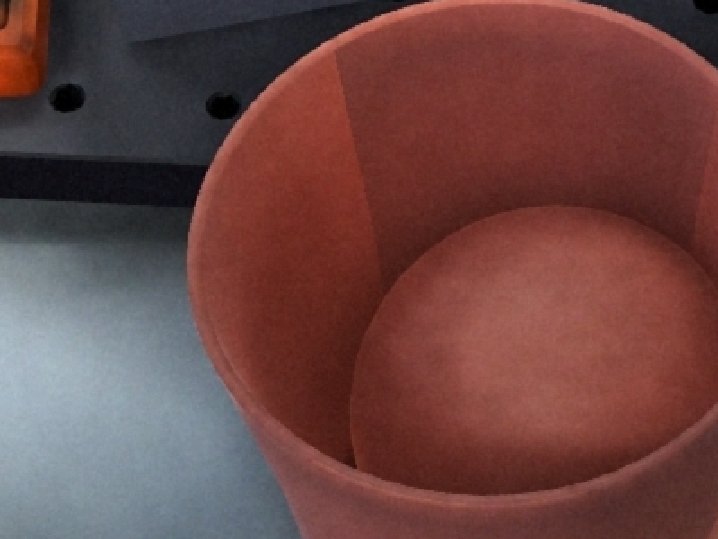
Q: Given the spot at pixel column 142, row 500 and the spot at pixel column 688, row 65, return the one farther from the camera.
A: the spot at pixel column 142, row 500
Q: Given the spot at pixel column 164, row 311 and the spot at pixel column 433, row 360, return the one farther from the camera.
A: the spot at pixel column 164, row 311
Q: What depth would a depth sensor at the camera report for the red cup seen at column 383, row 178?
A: around 40.9cm
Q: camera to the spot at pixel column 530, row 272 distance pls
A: around 39.0cm
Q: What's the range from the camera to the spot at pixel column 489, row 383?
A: around 38.4cm
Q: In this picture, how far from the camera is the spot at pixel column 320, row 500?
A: around 36.7cm
